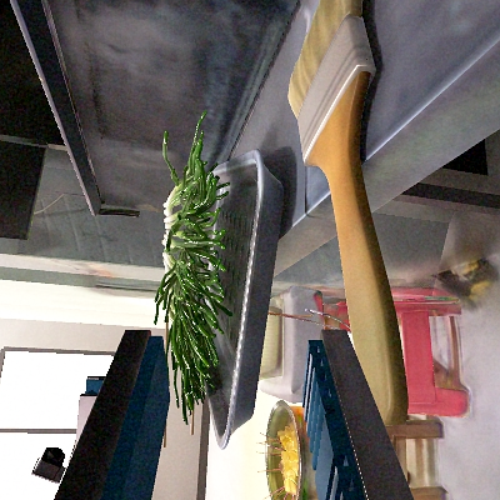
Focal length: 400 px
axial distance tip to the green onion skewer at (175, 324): 204 mm
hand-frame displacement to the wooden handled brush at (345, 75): 43 mm to the right, 57 mm up, 100 mm forward
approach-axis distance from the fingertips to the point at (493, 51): 42 mm
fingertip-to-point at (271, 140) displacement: 25 mm to the right, 0 mm up, 231 mm forward
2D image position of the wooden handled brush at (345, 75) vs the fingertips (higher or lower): higher
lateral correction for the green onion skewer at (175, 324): left
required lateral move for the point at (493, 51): right
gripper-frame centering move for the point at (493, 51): 65 mm to the right, 67 mm up
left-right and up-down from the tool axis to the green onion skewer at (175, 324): 55 mm to the left, 153 mm down
